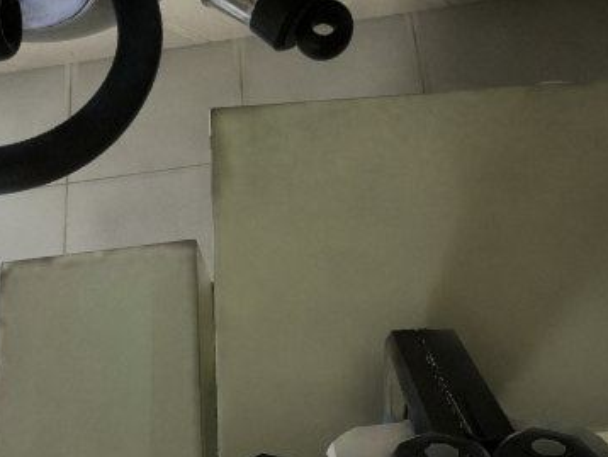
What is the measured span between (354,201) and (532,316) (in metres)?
0.038

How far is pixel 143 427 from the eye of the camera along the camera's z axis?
0.220m

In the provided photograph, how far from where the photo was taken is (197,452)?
0.709ft

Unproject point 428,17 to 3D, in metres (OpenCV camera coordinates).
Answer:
(0.077, -0.130, 0.683)

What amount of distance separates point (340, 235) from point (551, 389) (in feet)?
0.148

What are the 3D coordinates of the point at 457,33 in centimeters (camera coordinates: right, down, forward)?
(9.3, -11.9, 67.4)

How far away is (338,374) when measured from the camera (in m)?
0.181

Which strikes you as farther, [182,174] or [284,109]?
[182,174]

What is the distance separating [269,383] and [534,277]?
0.050 m

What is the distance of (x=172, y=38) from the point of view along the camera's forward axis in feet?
2.260

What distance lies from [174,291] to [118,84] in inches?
7.78

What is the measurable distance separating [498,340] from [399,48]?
1.659 feet

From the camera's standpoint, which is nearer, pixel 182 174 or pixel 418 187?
pixel 418 187

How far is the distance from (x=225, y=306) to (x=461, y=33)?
0.514 meters

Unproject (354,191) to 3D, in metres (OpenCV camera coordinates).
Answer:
(0.009, -0.007, 0.201)

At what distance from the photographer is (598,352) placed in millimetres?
183

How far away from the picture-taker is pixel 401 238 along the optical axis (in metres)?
0.196

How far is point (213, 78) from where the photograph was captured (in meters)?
0.678

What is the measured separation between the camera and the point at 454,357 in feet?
0.516

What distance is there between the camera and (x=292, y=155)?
206 mm
